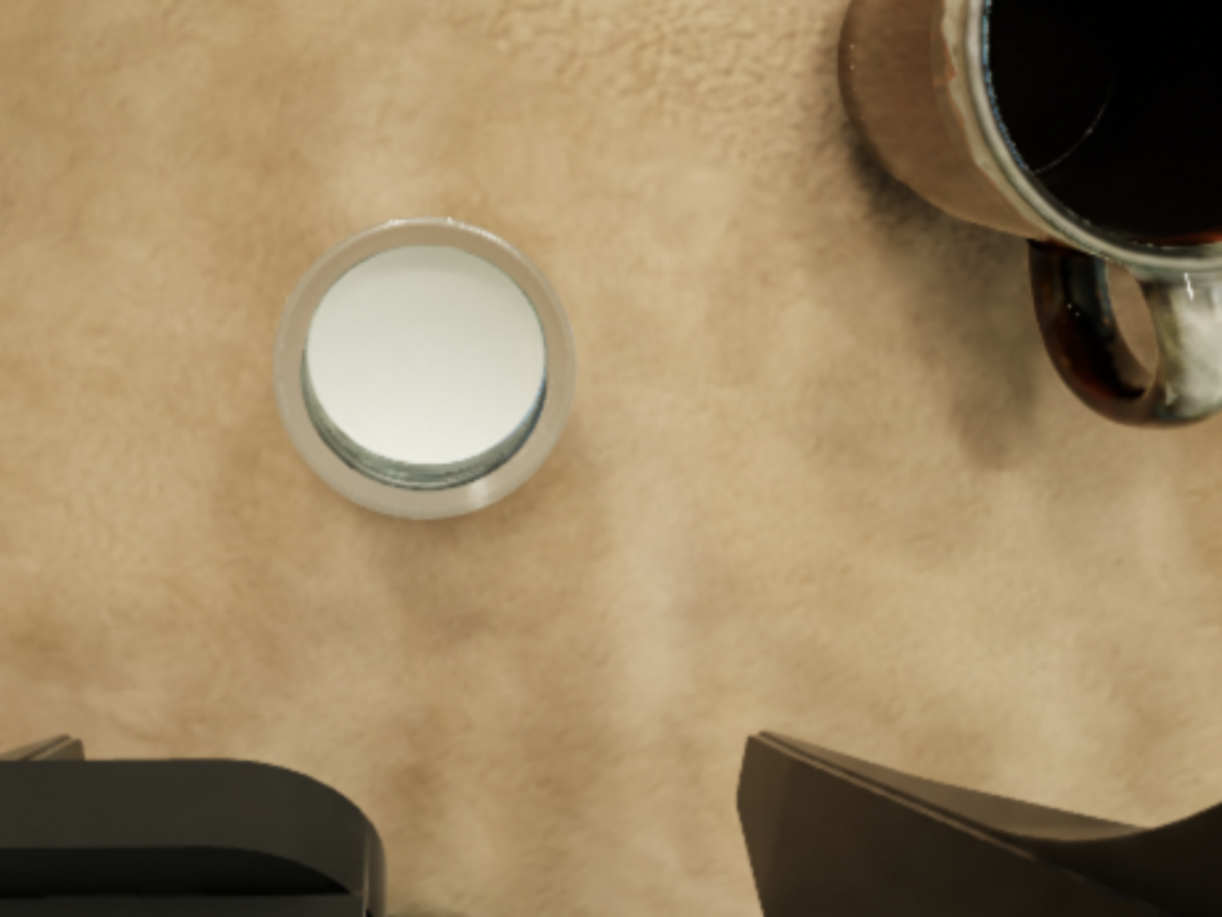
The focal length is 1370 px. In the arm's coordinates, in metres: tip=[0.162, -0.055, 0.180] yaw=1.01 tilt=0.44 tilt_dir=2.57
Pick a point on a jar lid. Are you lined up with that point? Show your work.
Jar lid: at (420, 324)
Where the gripper would land: (413, 478)
Offset right in the picture ≈ 0.001 m
Offset up in the picture ≈ 0.040 m
Picture right, in the arm's axes = (cos(yaw), sin(yaw)) = (cos(1.01), sin(1.01)) = (0.532, 0.847)
Picture up, in the arm's axes = (-sin(yaw), cos(yaw)) = (-0.847, 0.532)
Move = offset right * picture right + offset up * picture up = 0.001 * (0.532, 0.847) + 0.040 * (-0.847, 0.532) = (-0.033, 0.022) m
Goal = tip + move = (0.162, -0.055) + (-0.033, 0.022) = (0.129, -0.033) m
Distance to move = sqrt((-0.033)^2 + 0.022^2) = 0.040 m
Lined up (within 0.02 m)? 0.040 >= 0.02, so no
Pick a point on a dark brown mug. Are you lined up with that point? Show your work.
Dark brown mug: at (1122, 107)
Where the gripper would land: (413, 478)
Offset right in the picture ≈ 0.145 m
Offset up in the picture ≈ 0.081 m
Picture right, in the arm's axes = (cos(yaw), sin(yaw)) = (cos(1.01), sin(1.01)) = (0.532, 0.847)
Picture up, in the arm's axes = (-sin(yaw), cos(yaw)) = (-0.847, 0.532)
Move = offset right * picture right + offset up * picture up = 0.145 * (0.532, 0.847) + 0.081 * (-0.847, 0.532) = (0.009, 0.166) m
Goal = tip + move = (0.162, -0.055) + (0.009, 0.166) = (0.171, 0.111) m
Distance to move = sqrt(0.009^2 + 0.166^2) = 0.166 m
Lined up (within 0.02 m)? 0.166 >= 0.02, so no
